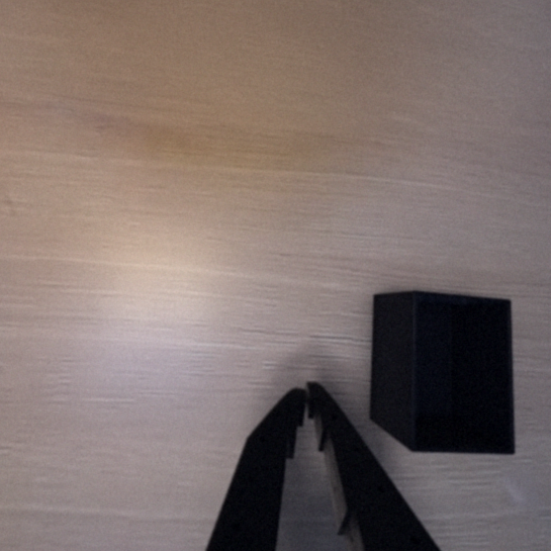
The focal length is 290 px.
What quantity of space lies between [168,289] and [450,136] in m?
0.201

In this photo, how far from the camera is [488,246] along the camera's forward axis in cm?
18.8

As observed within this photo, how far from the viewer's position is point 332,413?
0.087 m

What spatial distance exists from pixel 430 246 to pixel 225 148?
13.7cm

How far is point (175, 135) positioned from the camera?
0.161 meters

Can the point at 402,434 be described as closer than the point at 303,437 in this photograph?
Yes

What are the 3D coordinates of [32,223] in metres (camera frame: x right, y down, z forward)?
(-0.127, -0.027, 0.143)

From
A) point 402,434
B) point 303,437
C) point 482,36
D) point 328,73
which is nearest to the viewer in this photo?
point 402,434

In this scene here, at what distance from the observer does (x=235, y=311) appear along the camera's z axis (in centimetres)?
15.6

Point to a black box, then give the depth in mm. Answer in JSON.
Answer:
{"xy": [459, 349], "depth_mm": 167}

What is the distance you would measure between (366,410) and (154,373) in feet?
0.382

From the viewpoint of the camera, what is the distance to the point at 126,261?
0.149 meters

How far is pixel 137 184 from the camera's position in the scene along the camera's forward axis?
6.07 inches

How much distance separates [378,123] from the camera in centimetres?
18.5

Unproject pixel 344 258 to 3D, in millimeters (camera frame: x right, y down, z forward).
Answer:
(40, -10, 170)

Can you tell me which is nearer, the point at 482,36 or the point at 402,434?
the point at 402,434

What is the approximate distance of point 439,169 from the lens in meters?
0.188

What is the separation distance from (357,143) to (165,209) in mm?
122
